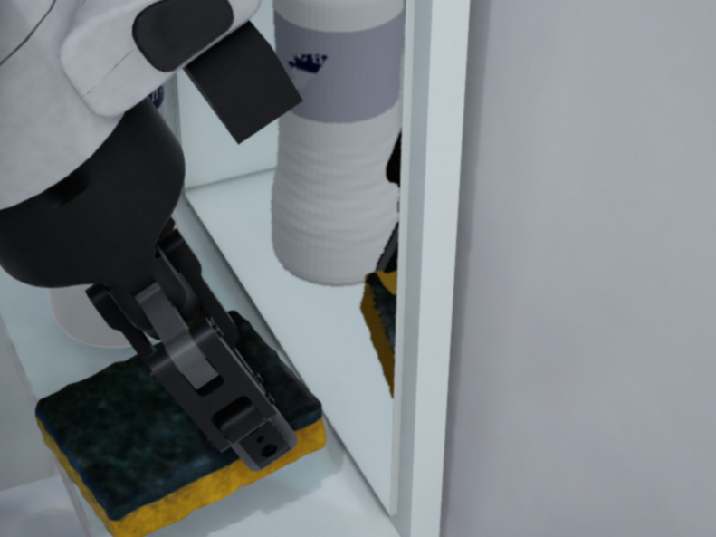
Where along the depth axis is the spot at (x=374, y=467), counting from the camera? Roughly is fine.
0.63 metres
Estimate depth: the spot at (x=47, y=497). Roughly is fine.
1.20 metres
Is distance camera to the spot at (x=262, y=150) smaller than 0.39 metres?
no
